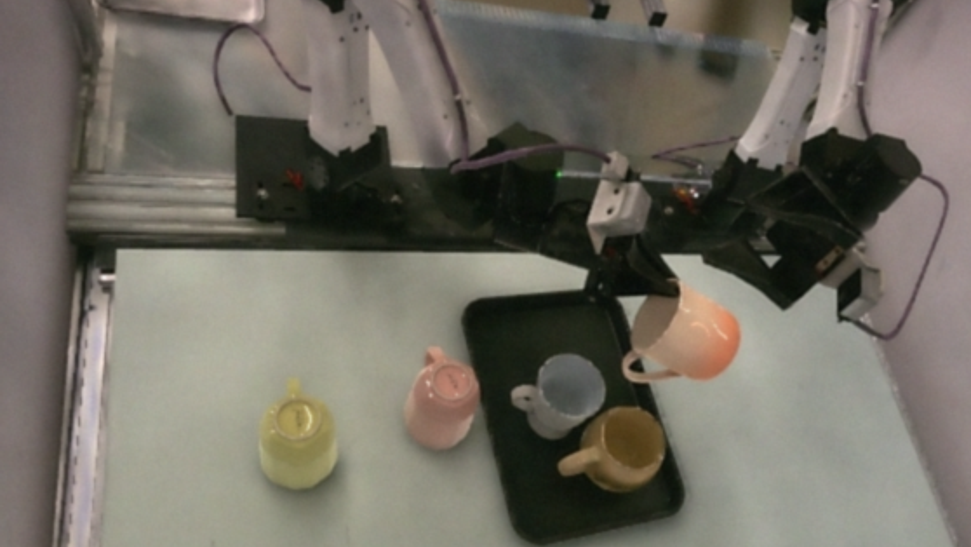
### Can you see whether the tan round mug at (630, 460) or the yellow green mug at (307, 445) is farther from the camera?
The tan round mug

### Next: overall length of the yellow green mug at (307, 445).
125 mm

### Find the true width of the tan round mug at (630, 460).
100 mm

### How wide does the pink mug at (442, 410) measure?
76 mm

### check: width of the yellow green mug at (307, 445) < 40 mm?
No

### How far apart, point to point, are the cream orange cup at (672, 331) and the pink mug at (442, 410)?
272 mm

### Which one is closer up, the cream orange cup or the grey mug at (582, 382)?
The cream orange cup

